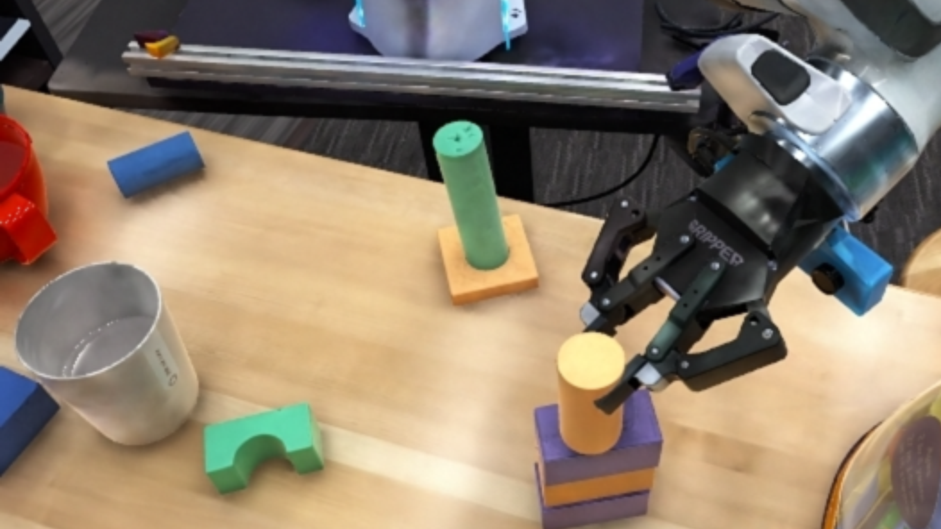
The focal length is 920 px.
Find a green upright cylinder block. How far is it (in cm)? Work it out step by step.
Pixel: (457, 158)
Edges: (449, 201), (495, 190)
Size in the image = sqrt((495 - 449)^2 + (201 - 190)^2) = 47 px
Actual size ≈ 3.7 cm
Distance from the camera = focal length * actual size / size in the image = 920 * 3.7 / 47 = 72.4 cm
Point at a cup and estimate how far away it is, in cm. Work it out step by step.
Pixel: (118, 315)
Edges: (46, 286), (192, 410)
Size in the image = sqrt((192 - 46)^2 + (410 - 286)^2) = 192 px
Actual size ≈ 13.8 cm
Distance from the camera = focal length * actual size / size in the image = 920 * 13.8 / 192 = 66.1 cm
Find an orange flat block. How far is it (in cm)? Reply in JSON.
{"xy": [458, 268], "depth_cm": 78.4}
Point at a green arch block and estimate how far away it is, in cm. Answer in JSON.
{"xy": [240, 447], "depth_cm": 66.0}
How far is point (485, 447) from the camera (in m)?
0.70
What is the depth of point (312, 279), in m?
0.80
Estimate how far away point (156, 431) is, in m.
0.69
